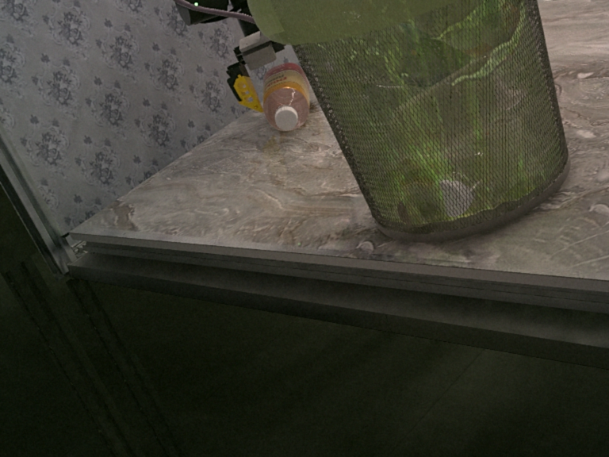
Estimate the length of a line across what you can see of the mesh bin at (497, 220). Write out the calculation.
Actual size ≈ 21.4 cm
Edge pixels: (341, 151), (556, 93)
Size in pixels = sqrt((556 - 341)^2 + (151 - 93)^2) = 223 px
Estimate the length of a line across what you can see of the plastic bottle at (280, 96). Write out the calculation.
Actual size ≈ 6.8 cm
Edge pixels: (263, 96), (309, 96)
Size in pixels = 309 - 263 = 46 px
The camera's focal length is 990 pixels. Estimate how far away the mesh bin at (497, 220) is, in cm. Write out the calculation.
Distance = focal length * actual size / size in pixels = 990 * 21.4 / 223 = 95.0 cm
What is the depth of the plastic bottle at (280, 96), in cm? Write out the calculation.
Distance = focal length * actual size / size in pixels = 990 * 6.8 / 46 = 146.3 cm
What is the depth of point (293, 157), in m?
1.311
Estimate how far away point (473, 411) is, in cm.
197.6
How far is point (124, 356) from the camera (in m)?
1.484
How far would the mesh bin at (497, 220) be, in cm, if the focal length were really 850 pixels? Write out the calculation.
Distance = focal length * actual size / size in pixels = 850 * 21.4 / 223 = 81.6 cm
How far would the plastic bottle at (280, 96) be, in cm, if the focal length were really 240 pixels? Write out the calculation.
Distance = focal length * actual size / size in pixels = 240 * 6.8 / 46 = 35.5 cm
